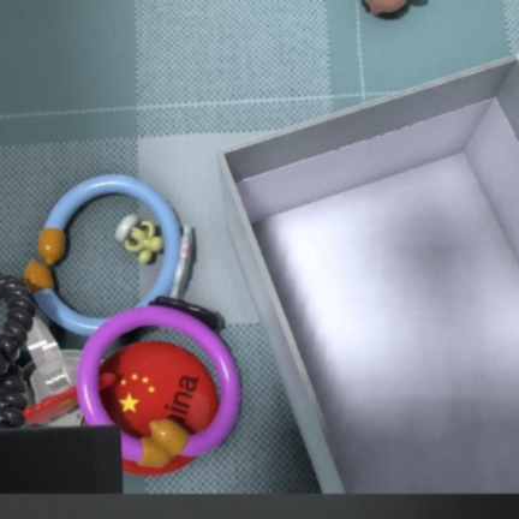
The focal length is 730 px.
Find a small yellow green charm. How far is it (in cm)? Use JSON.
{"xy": [130, 225], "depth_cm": 26.0}
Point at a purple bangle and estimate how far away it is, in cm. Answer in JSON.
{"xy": [171, 314], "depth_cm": 24.5}
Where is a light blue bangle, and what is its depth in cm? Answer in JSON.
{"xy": [49, 245], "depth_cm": 26.0}
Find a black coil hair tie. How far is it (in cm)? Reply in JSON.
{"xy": [25, 309], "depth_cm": 23.3}
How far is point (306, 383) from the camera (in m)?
0.190
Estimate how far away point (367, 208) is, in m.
0.273
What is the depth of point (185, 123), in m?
0.286
